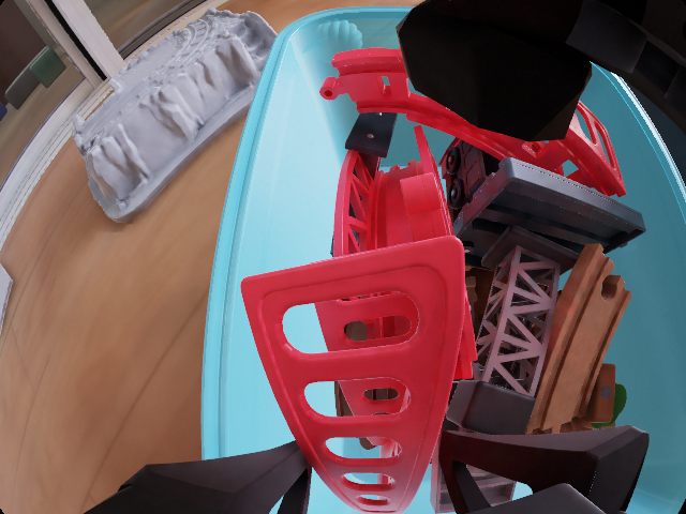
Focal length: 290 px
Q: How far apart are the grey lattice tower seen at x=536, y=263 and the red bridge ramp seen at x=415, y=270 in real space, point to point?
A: 10.7 centimeters
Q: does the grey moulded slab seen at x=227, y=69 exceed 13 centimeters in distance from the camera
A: Yes
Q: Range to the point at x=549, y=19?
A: 1.0 centimeters
